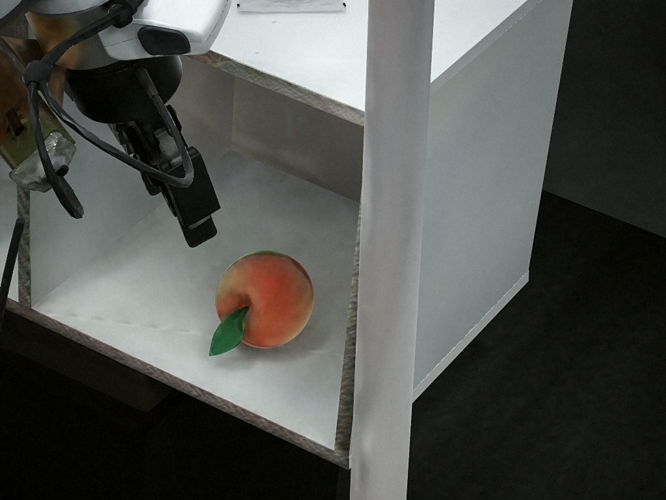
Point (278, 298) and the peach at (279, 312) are 0.01 metres apart.
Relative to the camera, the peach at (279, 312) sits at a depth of 1.67 metres.
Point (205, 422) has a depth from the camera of 1.80 metres.
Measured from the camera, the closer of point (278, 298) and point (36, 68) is point (36, 68).
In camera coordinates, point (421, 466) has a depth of 2.37 metres.
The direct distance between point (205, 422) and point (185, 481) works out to 0.05 metres.
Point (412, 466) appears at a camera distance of 2.36 metres.
